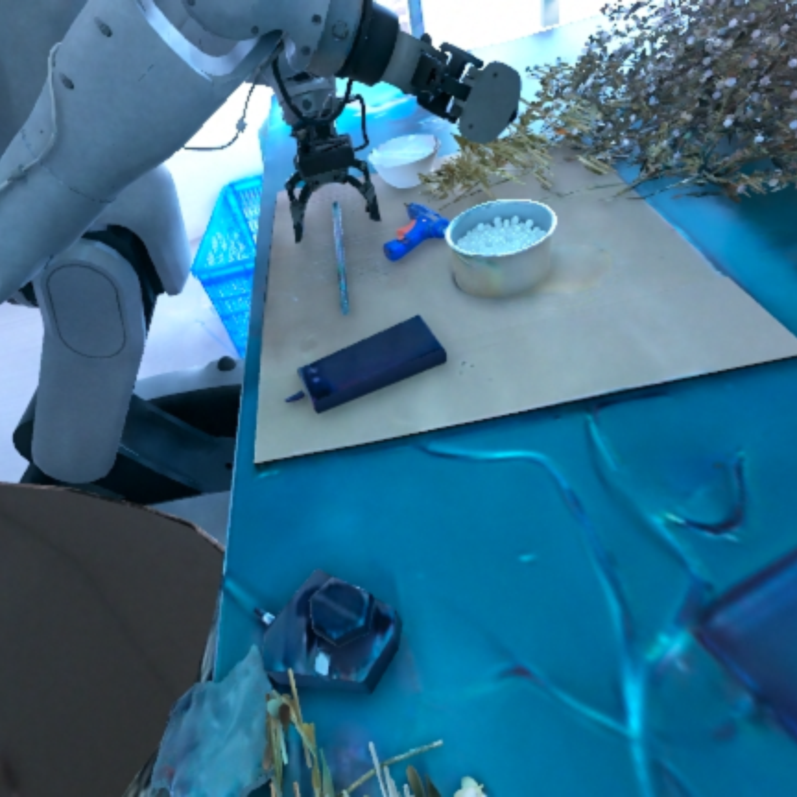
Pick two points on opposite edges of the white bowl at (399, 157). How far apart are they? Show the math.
True span ≈ 11.3 cm
Edges: (368, 161), (434, 161)
Span in pixels = 434 - 368 = 66 px
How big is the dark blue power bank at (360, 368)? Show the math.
True span ≈ 14.7 cm
Edges: (306, 392), (435, 337)
Span in pixels = √((435 - 306)² + (392 - 337)²) = 140 px
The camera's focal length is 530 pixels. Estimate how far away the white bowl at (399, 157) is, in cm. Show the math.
Depth = focal length · true span / span in pixels = 530 · 11.3 / 66 = 90.7 cm
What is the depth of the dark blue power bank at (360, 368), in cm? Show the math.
Depth = focal length · true span / span in pixels = 530 · 14.7 / 140 = 55.6 cm
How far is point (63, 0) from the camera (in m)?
0.545
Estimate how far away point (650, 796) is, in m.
0.294
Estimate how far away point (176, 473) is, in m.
1.117
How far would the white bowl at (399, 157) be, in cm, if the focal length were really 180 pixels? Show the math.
Depth = focal length · true span / span in pixels = 180 · 11.3 / 66 = 30.8 cm
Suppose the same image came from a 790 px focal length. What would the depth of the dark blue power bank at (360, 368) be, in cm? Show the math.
Depth = focal length · true span / span in pixels = 790 · 14.7 / 140 = 83.0 cm
